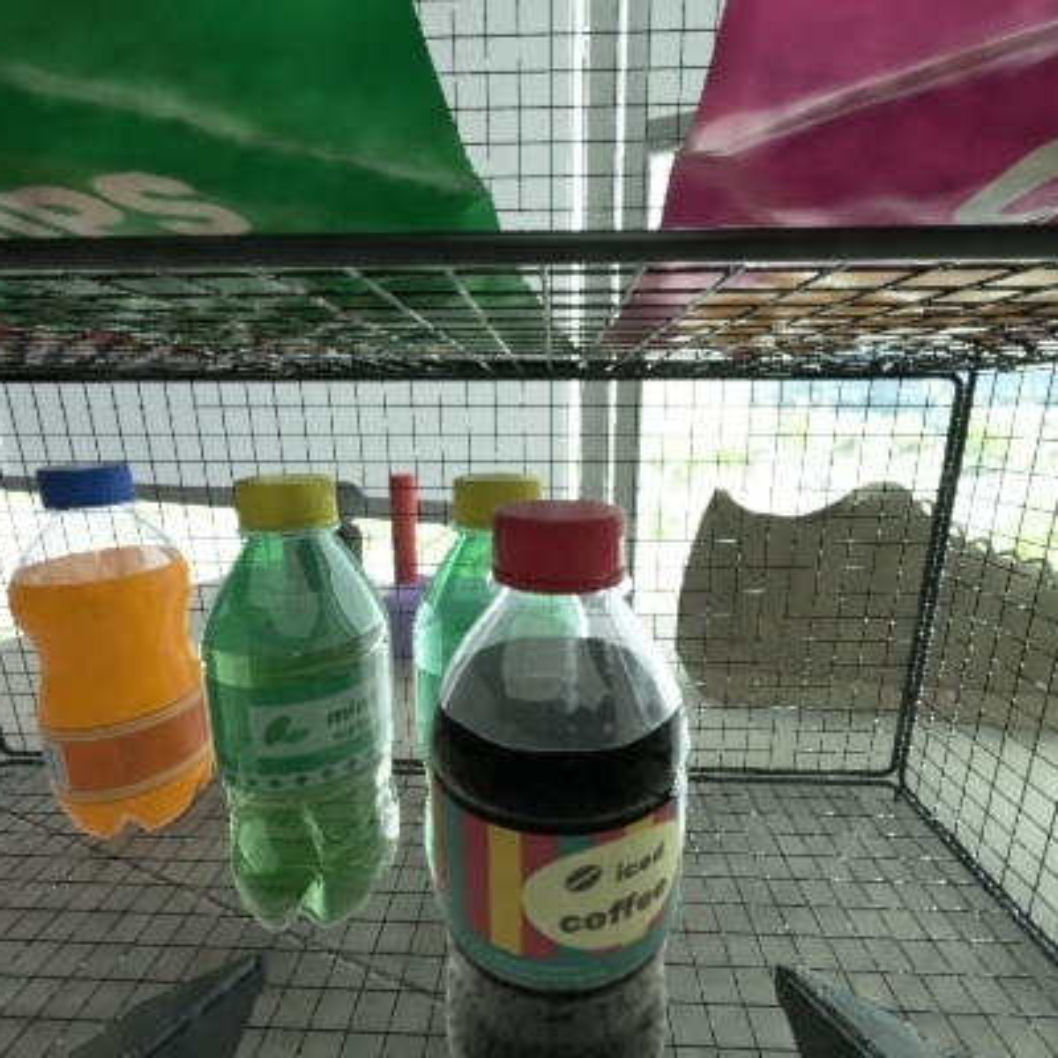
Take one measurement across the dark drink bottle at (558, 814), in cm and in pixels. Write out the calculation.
Physical size ≈ 5.7 cm
Opposite edges: (431, 814), (684, 814)
Apparent size = 684 - 431 = 253 px
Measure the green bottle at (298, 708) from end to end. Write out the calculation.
Physical size ≈ 13.6 cm
Opposite edges: (288, 531), (311, 920)
Apparent size = sqrt((311 - 288)^2 + (920 - 531)^2) = 390 px
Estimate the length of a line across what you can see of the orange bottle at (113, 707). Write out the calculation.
Physical size ≈ 13.6 cm
Opposite edges: (90, 508), (126, 820)
Apparent size = sqrt((126 - 90)^2 + (820 - 508)^2) = 314 px
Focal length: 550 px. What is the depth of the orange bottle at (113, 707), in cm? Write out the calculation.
Distance from the camera = focal length * physical size / apparent size = 550 * 13.6 / 314 = 23.8 cm
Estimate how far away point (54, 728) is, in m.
0.224
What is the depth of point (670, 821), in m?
0.120
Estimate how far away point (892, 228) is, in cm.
6.0
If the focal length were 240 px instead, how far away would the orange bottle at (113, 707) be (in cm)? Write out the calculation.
Distance from the camera = focal length * physical size / apparent size = 240 * 13.6 / 314 = 10.4 cm
